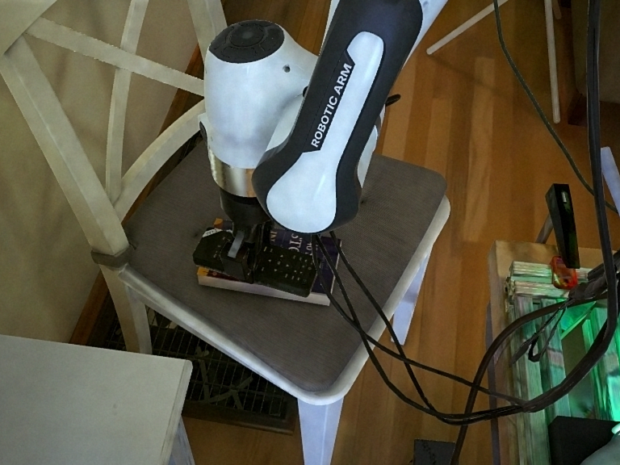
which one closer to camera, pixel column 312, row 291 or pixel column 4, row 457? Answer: pixel column 4, row 457
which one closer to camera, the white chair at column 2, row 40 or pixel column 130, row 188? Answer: the white chair at column 2, row 40
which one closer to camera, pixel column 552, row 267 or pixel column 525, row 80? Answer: pixel column 552, row 267
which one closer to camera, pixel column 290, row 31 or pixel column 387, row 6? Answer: pixel column 387, row 6
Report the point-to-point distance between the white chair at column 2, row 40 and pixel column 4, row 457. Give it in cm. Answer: 43.7 centimetres
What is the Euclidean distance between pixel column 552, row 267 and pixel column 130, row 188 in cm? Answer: 62.8 centimetres
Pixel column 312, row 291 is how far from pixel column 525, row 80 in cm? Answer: 134.0 centimetres
